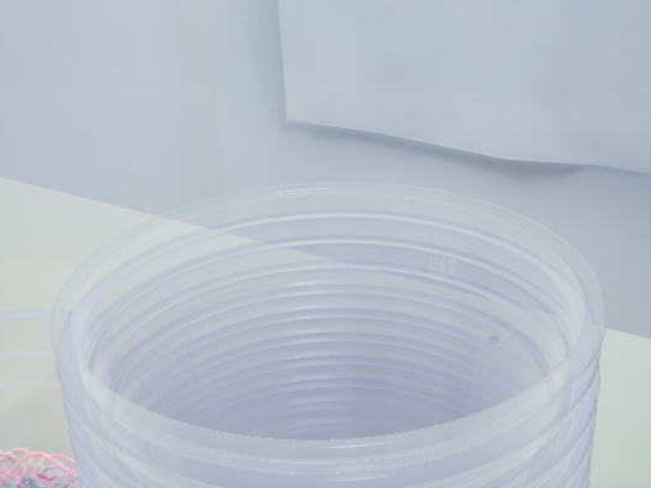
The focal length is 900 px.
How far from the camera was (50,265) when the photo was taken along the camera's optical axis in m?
0.49

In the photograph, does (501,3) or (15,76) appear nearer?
(501,3)

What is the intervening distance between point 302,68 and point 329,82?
0.170 feet

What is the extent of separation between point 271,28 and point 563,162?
0.51 meters

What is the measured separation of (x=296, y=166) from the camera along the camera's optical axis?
1517 millimetres

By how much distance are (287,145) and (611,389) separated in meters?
1.18

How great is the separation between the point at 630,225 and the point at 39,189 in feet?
2.92

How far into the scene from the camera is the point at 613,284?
4.233 ft

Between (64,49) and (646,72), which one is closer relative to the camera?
(646,72)

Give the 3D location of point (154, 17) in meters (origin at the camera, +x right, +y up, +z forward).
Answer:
(-0.279, 0.369, 1.462)

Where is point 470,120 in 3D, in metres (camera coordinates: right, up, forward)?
(0.210, 0.180, 1.309)

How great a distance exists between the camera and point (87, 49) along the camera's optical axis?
4.745 feet

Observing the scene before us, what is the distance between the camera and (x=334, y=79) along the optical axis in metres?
1.41

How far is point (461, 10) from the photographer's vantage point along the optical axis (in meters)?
1.25

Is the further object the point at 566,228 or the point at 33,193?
the point at 566,228

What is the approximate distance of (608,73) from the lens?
1.18 metres

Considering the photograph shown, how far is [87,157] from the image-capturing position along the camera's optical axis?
59.72 inches

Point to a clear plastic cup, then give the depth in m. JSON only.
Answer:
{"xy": [358, 389], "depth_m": 0.212}
